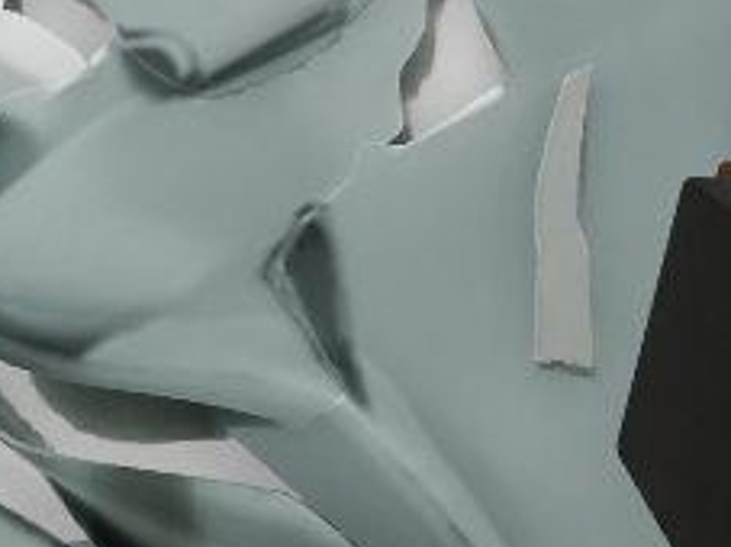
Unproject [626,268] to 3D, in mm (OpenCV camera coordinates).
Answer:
(39, -1, 142)

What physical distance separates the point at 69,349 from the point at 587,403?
75 millimetres

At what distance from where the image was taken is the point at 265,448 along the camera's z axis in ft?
0.428

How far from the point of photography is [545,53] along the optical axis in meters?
0.161

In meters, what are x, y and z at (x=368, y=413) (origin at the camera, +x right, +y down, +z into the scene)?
(-0.001, 0.021, 0.130)

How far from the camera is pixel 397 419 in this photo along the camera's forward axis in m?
0.130

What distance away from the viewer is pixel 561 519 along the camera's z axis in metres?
0.124

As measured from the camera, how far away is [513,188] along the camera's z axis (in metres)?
0.147

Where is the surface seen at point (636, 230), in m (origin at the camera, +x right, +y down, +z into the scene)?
(0.042, -0.008, 0.146)

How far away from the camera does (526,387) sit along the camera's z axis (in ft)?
0.431

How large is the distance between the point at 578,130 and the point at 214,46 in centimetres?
6.3

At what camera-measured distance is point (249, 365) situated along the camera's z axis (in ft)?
0.418

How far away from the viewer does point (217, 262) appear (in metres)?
0.127

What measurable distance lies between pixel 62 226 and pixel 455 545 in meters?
0.072

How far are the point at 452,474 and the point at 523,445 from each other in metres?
0.011

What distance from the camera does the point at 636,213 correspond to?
147 mm
